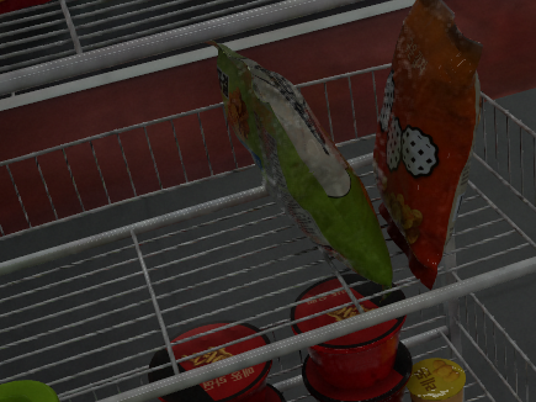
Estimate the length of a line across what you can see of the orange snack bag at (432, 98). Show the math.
True size ~ 21.8 cm
Endpoints: (404, 252), (450, 8)
Apparent size = sqrt((450 - 404)**2 + (252 - 8)**2) = 248 px
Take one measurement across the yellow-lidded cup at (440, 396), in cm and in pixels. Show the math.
True size ~ 5.8 cm
Endpoints: (410, 394), (463, 399)
Apparent size = sqrt((463 - 410)**2 + (399 - 394)**2) = 53 px
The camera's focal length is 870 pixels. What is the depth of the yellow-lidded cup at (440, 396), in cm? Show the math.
Distance from the camera = focal length * true size / apparent size = 870 * 5.8 / 53 = 95.2 cm
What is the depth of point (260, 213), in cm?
209.0
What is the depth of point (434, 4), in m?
0.724
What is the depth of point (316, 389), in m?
0.929
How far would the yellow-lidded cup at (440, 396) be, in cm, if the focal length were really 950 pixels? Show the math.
Distance from the camera = focal length * true size / apparent size = 950 * 5.8 / 53 = 104.0 cm
